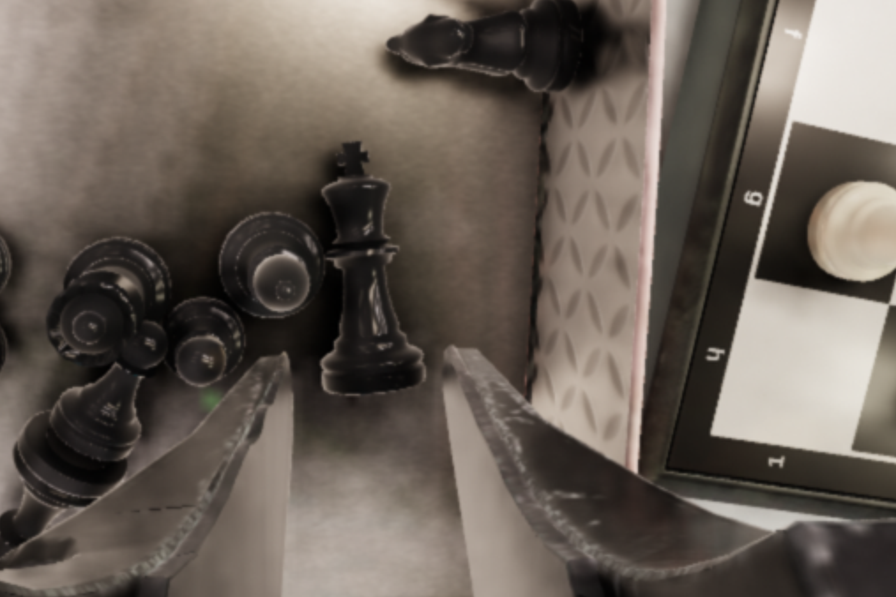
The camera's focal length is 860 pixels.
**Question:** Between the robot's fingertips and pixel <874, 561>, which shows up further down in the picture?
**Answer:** pixel <874, 561>

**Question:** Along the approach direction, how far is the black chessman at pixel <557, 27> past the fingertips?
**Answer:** around 0.049m

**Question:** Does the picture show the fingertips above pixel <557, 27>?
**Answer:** no

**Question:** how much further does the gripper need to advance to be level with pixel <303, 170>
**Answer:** around 0.040m

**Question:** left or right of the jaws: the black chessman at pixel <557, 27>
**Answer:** right

